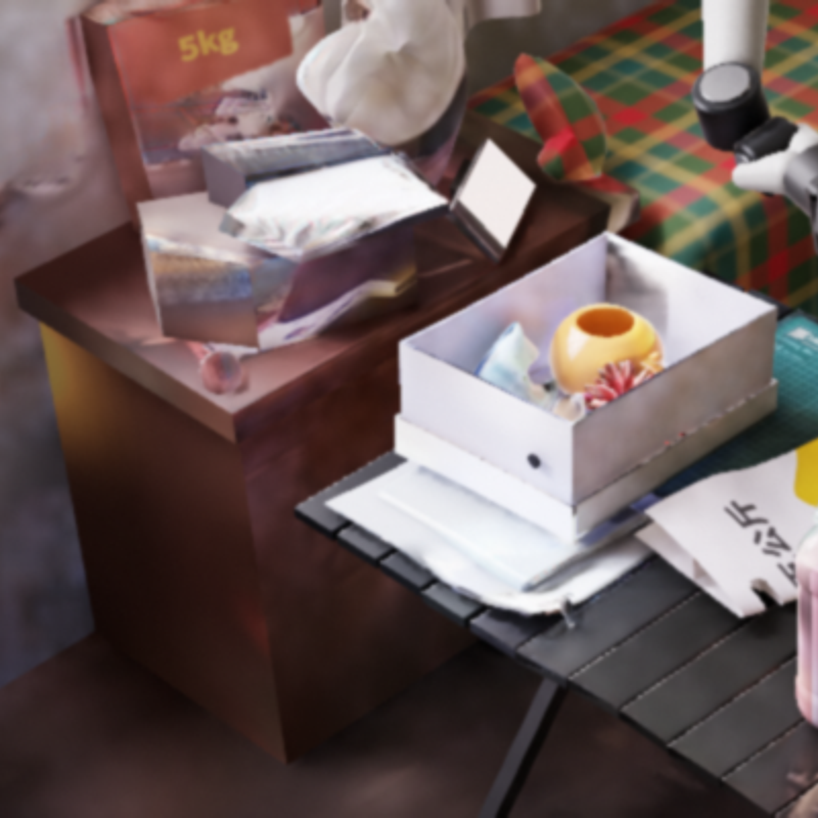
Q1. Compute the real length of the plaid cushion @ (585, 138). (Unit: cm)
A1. approx. 13 cm

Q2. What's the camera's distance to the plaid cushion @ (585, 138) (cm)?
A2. approx. 312 cm

